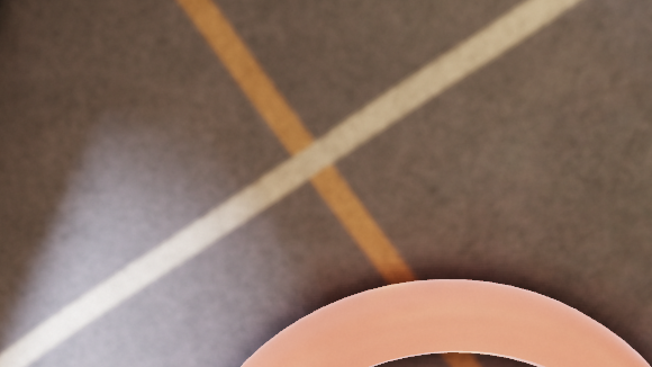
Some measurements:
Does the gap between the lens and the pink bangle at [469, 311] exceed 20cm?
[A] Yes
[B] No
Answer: [B] No
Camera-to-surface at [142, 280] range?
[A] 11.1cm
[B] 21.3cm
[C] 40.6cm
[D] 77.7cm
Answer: [A] 11.1cm
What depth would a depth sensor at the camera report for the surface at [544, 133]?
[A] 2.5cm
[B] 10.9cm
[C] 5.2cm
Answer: [B] 10.9cm
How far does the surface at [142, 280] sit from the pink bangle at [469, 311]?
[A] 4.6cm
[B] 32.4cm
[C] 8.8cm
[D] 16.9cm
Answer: [A] 4.6cm
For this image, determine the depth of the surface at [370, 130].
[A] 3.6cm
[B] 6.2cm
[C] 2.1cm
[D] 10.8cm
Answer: [D] 10.8cm
